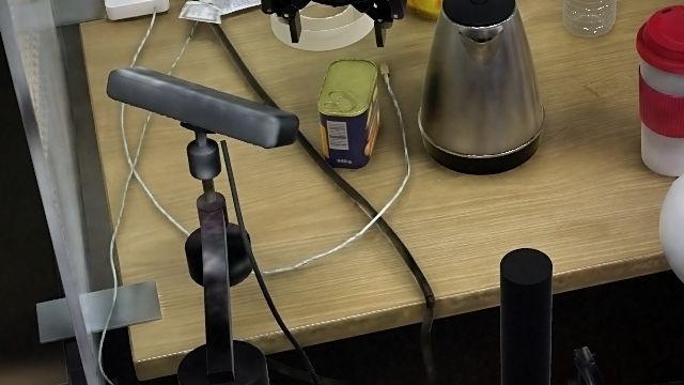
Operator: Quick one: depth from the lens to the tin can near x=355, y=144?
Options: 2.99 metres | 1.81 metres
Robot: 1.81 metres
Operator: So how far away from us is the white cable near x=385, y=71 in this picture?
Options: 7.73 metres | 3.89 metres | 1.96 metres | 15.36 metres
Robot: 1.96 metres
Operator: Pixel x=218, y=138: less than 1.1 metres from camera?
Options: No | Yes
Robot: No
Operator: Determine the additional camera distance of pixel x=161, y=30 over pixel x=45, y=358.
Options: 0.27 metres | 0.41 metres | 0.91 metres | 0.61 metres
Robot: 0.41 metres
